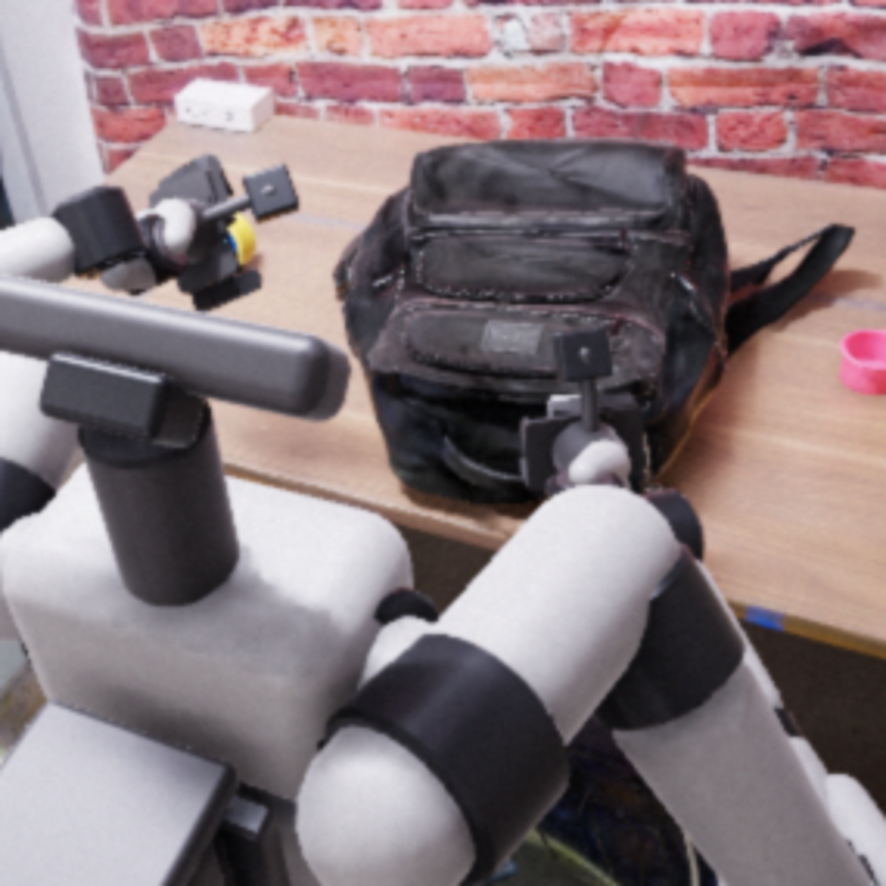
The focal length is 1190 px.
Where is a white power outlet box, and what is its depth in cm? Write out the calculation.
Position in the image: (234, 116)
Edges: (174, 100), (273, 112)
Size in pixels = √((273 − 174)² + (112 − 100)²) = 100 px
True size ≈ 15.6 cm
Depth = focal length × true size / size in pixels = 1190 × 15.6 / 100 = 185.6 cm
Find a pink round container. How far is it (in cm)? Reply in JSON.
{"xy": [862, 359], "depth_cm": 126.7}
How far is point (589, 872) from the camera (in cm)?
176.2
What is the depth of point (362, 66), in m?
1.769
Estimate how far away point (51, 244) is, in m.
0.915
